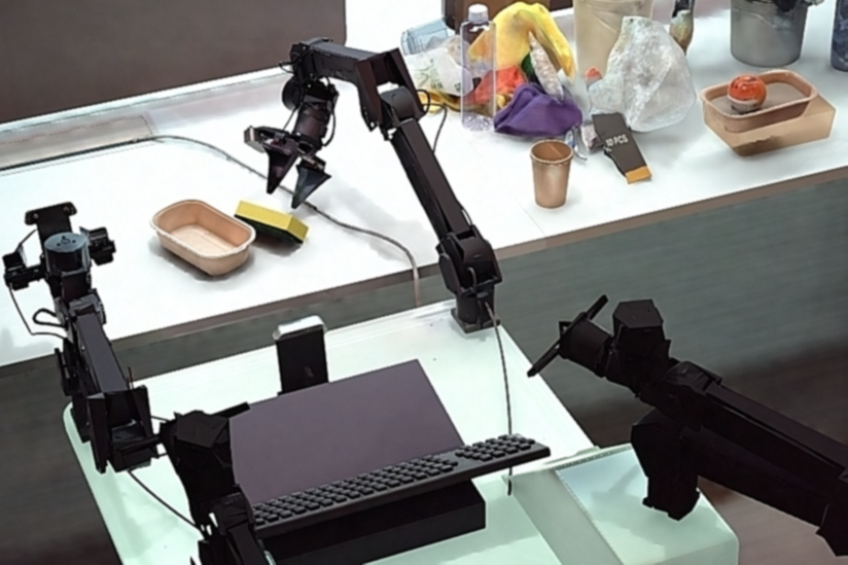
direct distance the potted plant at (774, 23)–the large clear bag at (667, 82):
0.4 m.
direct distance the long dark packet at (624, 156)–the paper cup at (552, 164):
0.2 m.
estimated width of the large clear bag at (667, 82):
0.1 m.
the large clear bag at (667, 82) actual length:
0.2 m.
